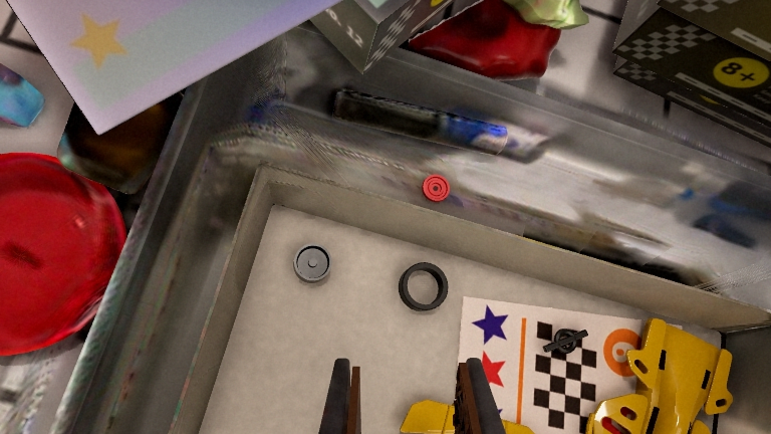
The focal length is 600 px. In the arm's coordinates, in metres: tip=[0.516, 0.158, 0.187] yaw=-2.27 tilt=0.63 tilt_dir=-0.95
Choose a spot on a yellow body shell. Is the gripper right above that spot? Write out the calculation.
Yellow body shell: pixel (678, 385)
Going straight down, the gripper lands at: (361, 386)
Error right in the picture ≈ 0.137 m
Error up in the picture ≈ 0.000 m
Picture right, in the arm's axes = (cos(yaw), sin(yaw)) = (cos(-2.27), sin(-2.27)) = (-0.644, -0.765)
Picture up, in the arm's axes = (-sin(yaw), cos(yaw)) = (0.765, -0.644)
Move = error right × picture right + error up × picture up = 0.137 × (-0.644, -0.765) + 0.000 × (0.765, -0.644) = (-0.088, -0.105) m
Goal = tip + move = (0.516, 0.158) + (-0.088, -0.105) = (0.428, 0.053) m
Length of the move = √((-0.088)² + (-0.105)²) = 0.137 m
Lined up (within 0.02 m)? 0.137 ≥ 0.02, so no
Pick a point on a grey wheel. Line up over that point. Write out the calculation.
Grey wheel: pixel (308, 270)
Going straight down, the gripper lands at: (361, 386)
Error right in the picture ≈ -0.024 m
Error up in the picture ≈ 0.048 m
Picture right, in the arm's axes = (cos(yaw), sin(yaw)) = (cos(-2.27), sin(-2.27)) = (-0.644, -0.765)
Picture up, in the arm's axes = (-sin(yaw), cos(yaw)) = (0.765, -0.644)
Move = error right × picture right + error up × picture up = -0.024 × (-0.644, -0.765) + 0.048 × (0.765, -0.644) = (0.052, -0.013) m
Goal = tip + move = (0.516, 0.158) + (0.052, -0.013) = (0.568, 0.145) m
Length of the move = √(0.052² + (-0.013)²) = 0.054 m
Lined up before the move (within 0.02 m)? 0.054 ≥ 0.02, so no
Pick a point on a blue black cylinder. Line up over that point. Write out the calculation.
Blue black cylinder: pixel (492, 134)
Going straight down, the gripper lands at: (361, 386)
Error right in the picture ≈ 0.056 m
Error up in the picture ≈ 0.112 m
Picture right, in the arm's axes = (cos(yaw), sin(yaw)) = (cos(-2.27), sin(-2.27)) = (-0.644, -0.765)
Picture up, in the arm's axes = (-sin(yaw), cos(yaw)) = (0.765, -0.644)
Move = error right × picture right + error up × picture up = 0.056 × (-0.644, -0.765) + 0.112 × (0.765, -0.644) = (0.050, -0.115) m
Goal = tip + move = (0.516, 0.158) + (0.050, -0.115) = (0.566, 0.043) m
Length of the move = √(0.050² + (-0.115)²) = 0.125 m
Lined up before the move (within 0.02 m)? 0.125 ≥ 0.02, so no
